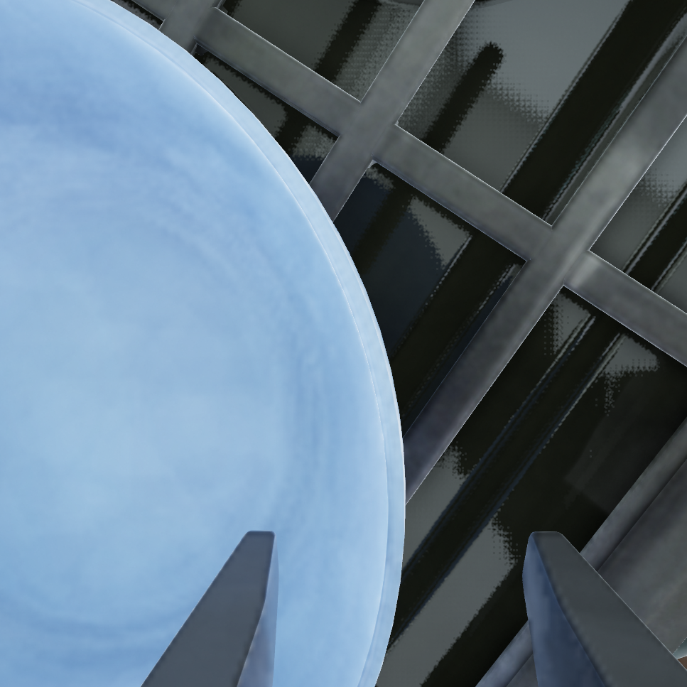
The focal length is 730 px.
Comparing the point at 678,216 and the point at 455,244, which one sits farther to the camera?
the point at 455,244

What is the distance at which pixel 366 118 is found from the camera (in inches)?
6.59

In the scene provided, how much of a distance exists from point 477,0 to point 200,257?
11.7 centimetres

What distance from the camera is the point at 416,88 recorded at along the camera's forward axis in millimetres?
165

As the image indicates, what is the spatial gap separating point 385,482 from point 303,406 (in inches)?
1.80

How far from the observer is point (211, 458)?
0.177 meters

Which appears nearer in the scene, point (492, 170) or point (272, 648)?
point (272, 648)

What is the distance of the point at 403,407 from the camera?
0.216 meters

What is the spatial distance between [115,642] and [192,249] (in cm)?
9.9

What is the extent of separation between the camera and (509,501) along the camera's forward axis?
200 mm

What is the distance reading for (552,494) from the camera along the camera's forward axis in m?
0.197

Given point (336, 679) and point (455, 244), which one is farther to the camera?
point (455, 244)

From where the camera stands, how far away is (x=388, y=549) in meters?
0.107

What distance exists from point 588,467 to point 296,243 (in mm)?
102

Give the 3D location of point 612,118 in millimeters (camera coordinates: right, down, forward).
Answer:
(72, -60, 195)

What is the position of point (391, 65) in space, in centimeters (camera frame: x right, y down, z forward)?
(1.1, -6.3, 16.5)

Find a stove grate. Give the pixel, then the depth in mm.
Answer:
(648, 545), 165 mm

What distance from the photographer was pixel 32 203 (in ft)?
0.584
